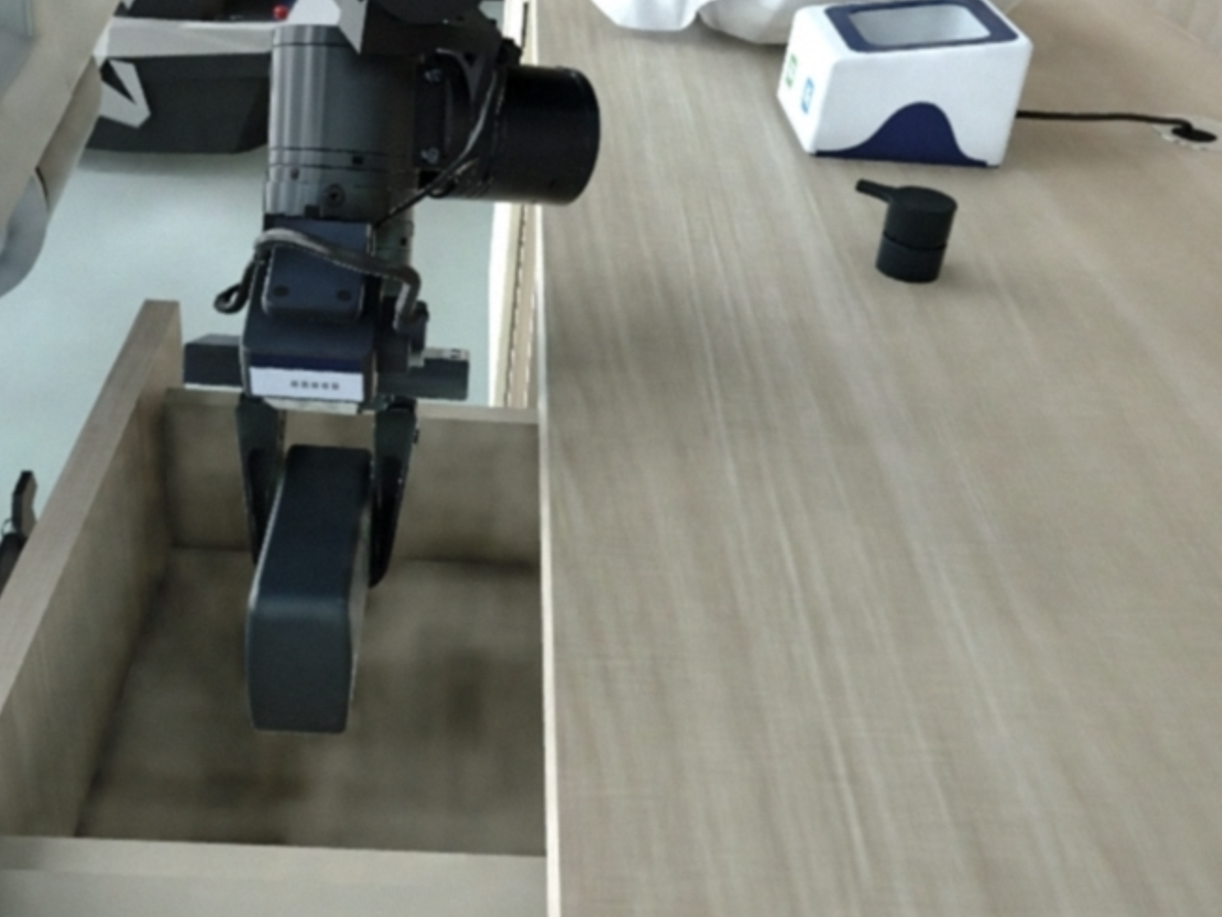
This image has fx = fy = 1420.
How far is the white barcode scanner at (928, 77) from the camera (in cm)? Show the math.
Physical size ≈ 13.6 cm
Endpoints: (783, 68), (1022, 83)
Apparent size = √((1022 − 783)² + (83 − 68)²) = 239 px
Depth = focal length × physical size ÷ apparent size = 1420 × 13.6 ÷ 239 = 80.8 cm
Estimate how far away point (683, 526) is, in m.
0.472
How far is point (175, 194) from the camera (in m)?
2.422
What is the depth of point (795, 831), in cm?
36.3
